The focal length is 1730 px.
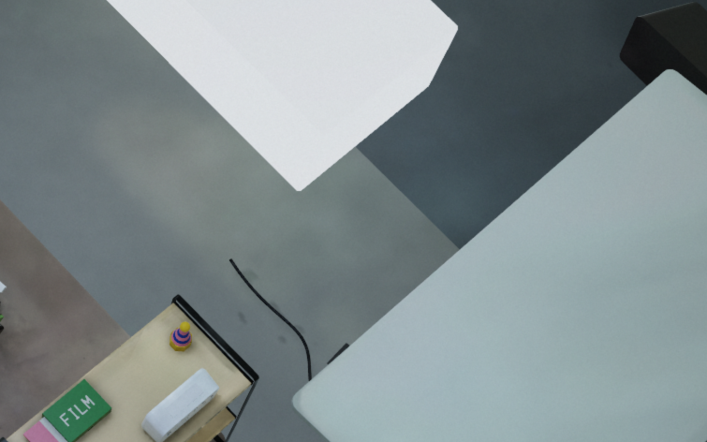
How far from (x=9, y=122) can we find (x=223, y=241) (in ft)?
2.062

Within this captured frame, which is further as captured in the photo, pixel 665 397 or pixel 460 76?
pixel 460 76

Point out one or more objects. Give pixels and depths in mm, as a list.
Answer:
- white digital clock (159, 431): 2846 mm
- film pack (68, 416): 2866 mm

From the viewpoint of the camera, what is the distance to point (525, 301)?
3.580 meters

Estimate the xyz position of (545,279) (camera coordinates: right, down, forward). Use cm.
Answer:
(40.0, 12.2, 361.3)

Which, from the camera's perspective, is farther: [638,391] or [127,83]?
[127,83]

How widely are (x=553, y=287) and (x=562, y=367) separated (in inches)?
7.03

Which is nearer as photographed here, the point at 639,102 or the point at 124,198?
the point at 639,102

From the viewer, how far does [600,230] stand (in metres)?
3.694

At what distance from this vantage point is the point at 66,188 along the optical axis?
4.392m

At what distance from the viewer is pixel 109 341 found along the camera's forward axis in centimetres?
332.3

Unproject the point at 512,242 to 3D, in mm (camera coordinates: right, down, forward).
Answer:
(333, 44, 3634)

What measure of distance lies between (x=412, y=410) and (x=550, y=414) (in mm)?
285

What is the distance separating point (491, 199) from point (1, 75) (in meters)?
1.332

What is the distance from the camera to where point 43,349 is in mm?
3287

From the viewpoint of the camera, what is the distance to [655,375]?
11.714 ft

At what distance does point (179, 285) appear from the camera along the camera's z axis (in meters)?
4.344

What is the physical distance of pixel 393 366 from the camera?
135.84 inches
